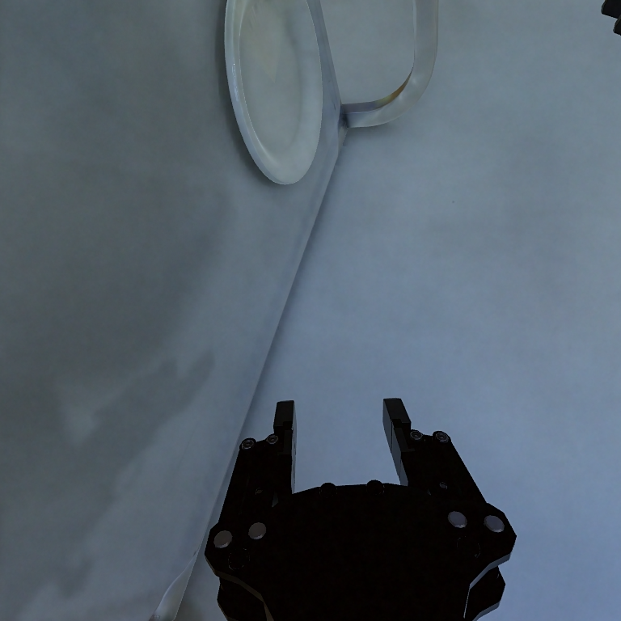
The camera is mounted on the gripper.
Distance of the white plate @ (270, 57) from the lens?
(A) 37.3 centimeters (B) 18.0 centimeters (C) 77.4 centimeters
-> A
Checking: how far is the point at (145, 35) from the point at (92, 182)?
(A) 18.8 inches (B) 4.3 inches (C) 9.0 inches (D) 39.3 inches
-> B
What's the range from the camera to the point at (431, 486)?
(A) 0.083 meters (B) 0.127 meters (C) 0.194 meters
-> B
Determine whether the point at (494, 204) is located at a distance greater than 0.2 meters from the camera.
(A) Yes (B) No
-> A
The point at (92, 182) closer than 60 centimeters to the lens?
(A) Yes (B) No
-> A
